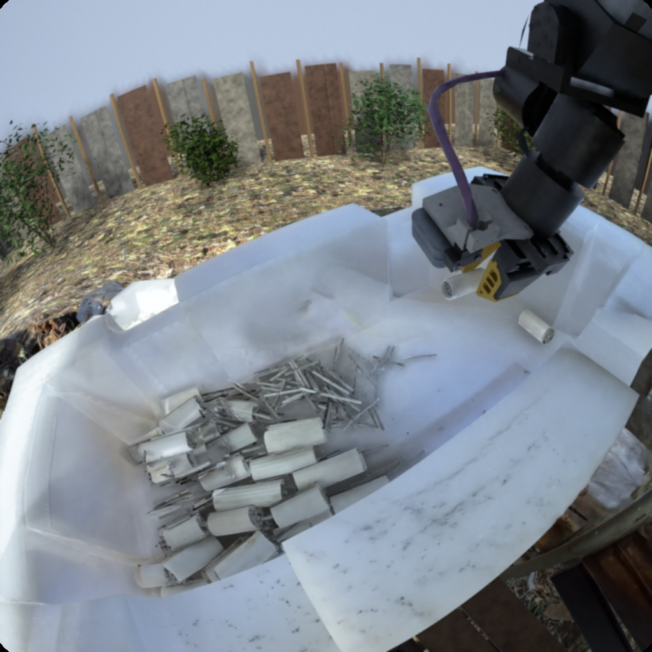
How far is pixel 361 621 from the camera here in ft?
0.26

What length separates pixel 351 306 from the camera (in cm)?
32.4

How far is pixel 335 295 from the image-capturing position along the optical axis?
30.8 cm

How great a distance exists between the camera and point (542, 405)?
126 millimetres

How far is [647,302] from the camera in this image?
0.519 ft

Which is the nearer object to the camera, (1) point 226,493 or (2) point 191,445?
(1) point 226,493

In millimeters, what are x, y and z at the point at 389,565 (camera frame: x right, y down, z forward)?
(24, 90, 92)

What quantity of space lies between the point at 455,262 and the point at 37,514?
0.32 m

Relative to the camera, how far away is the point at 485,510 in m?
0.10

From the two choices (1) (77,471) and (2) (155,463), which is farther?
(2) (155,463)

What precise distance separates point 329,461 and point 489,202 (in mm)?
228

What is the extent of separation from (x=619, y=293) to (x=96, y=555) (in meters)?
0.47

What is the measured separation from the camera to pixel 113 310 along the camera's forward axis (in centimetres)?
89.1

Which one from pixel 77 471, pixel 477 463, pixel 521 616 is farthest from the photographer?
pixel 521 616

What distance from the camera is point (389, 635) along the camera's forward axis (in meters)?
0.07

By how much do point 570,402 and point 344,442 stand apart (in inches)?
7.31

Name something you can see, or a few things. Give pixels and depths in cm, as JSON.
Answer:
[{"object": "off-white cylindrical tube", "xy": [454, 283], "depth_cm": 27.4}]

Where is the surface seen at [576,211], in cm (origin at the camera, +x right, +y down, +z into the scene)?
(27.3, -12.5, 24.9)
